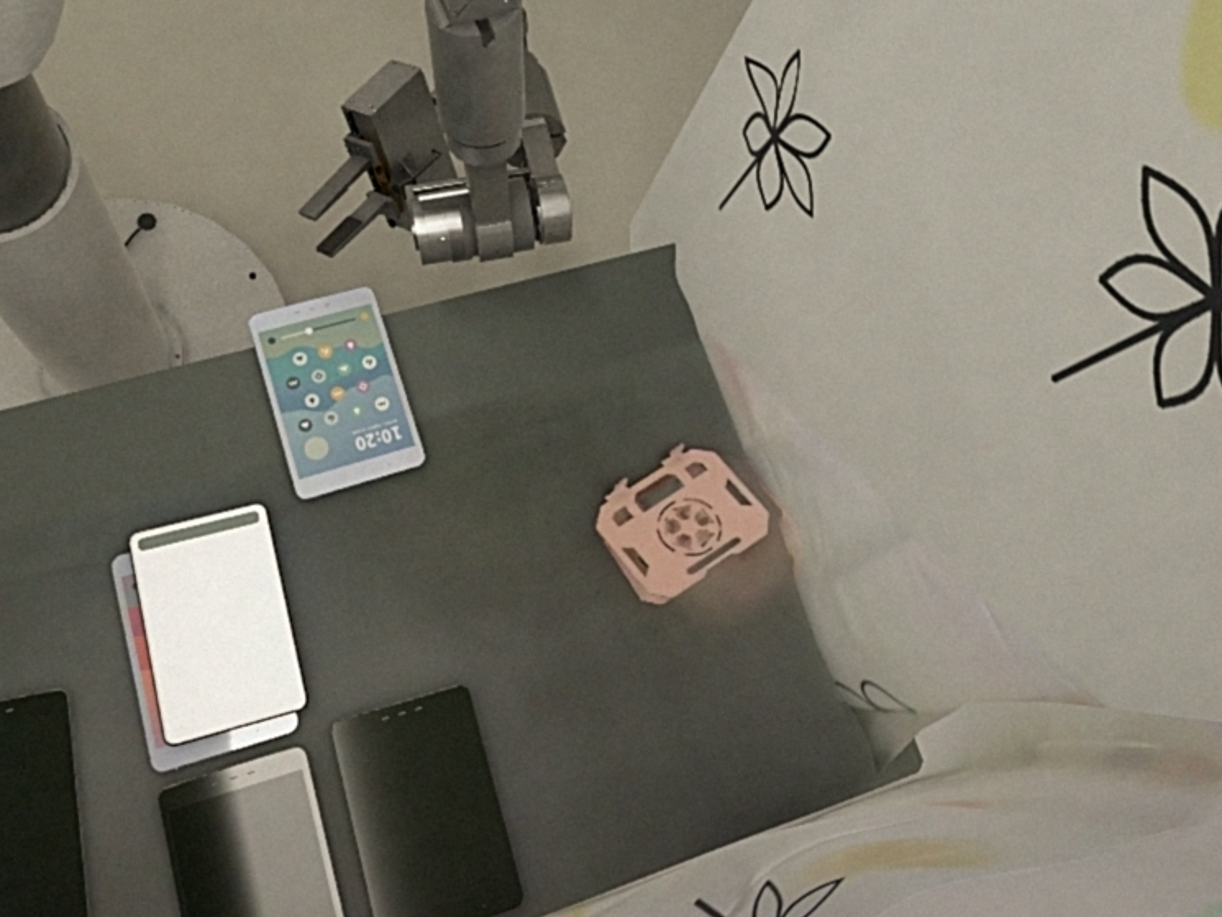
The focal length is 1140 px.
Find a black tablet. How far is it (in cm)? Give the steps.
Position in the image: (240, 878)
Edges: (177, 894), (331, 858)
Apparent size = √((331 − 177)² + (894 − 858)²) = 158 px
Physical size ≈ 13.5 cm
Depth = focal length × physical size / apparent size = 1140 × 13.5 / 158 = 97.4 cm
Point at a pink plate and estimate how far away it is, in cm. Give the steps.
Position in the image: (630, 533)
Edges: (615, 560), (738, 478)
Apparent size = √((738 − 615)² + (560 − 478)²) = 148 px
Physical size ≈ 15.0 cm
Depth = focal length × physical size / apparent size = 1140 × 15.0 / 148 = 115.5 cm
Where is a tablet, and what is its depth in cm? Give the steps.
Position in the image: (314, 384)
Edges: (308, 300), (363, 483)
Apparent size = √((363 − 308)² + (483 − 300)²) = 191 px
Physical size ≈ 20.2 cm
Depth = focal length × physical size / apparent size = 1140 × 20.2 / 191 = 120.6 cm
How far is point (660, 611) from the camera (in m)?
1.15
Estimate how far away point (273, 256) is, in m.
2.00
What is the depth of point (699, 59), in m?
2.26
